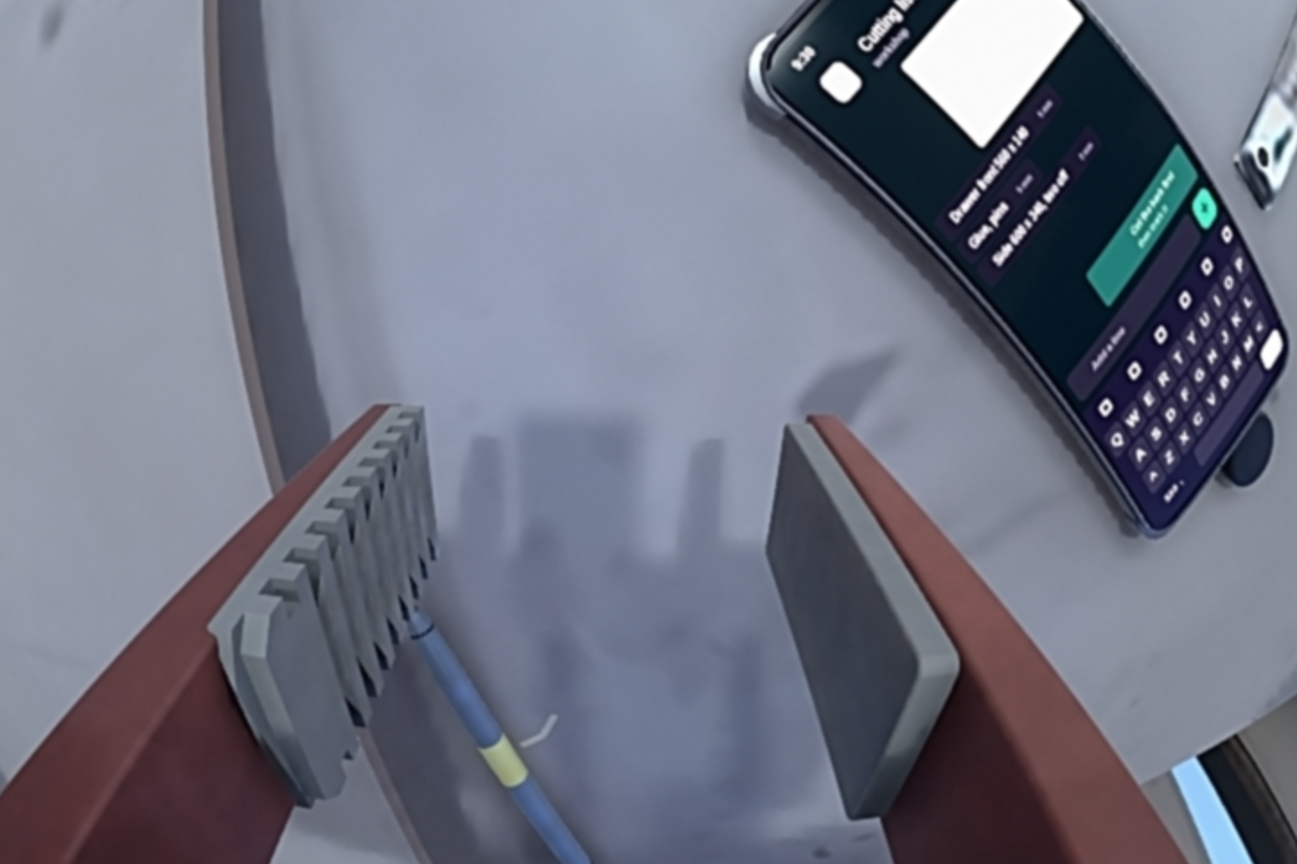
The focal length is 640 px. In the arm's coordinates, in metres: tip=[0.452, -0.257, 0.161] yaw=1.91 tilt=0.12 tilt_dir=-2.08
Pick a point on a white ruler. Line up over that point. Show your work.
White ruler: pixel (1260, 171)
Going straight down, the gripper lands at: (634, 370)
Gap right in the image ≈ 0.174 m
Gap up in the image ≈ 0.072 m
Image right, in the arm's axes = (cos(yaw), sin(yaw)) = (cos(1.91), sin(1.91)) = (-0.333, 0.943)
Image up, in the arm's axes = (-sin(yaw), cos(yaw)) = (-0.943, -0.333)
Move = gap right × image right + gap up × image up = 0.174 × (-0.333, 0.943) + 0.072 × (-0.943, -0.333) = (-0.126, 0.140) m
New position = tip + move = (0.452, -0.257) + (-0.126, 0.140) = (0.326, -0.117) m
Distance to move = √((-0.126)² + 0.140²) = 0.188 m
Lined up already (within 0.02 m)? 0.188 ≥ 0.02, so no
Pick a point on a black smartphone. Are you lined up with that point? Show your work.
Black smartphone: pixel (886, 78)
Going straight down, the gripper lands at: (634, 370)
Gap right in the image ≈ 0.050 m
Gap up in the image ≈ 0.065 m
Image right, in the arm's axes = (cos(yaw), sin(yaw)) = (cos(1.91), sin(1.91)) = (-0.333, 0.943)
Image up, in the arm's axes = (-sin(yaw), cos(yaw)) = (-0.943, -0.333)
Move = gap right × image right + gap up × image up = 0.050 × (-0.333, 0.943) + 0.065 × (-0.943, -0.333) = (-0.078, 0.026) m
New position = tip + move = (0.452, -0.257) + (-0.078, 0.026) = (0.374, -0.231) m
Distance to move = √((-0.078)² + 0.026²) = 0.082 m
Lined up (within 0.02 m)? 0.082 ≥ 0.02, so no
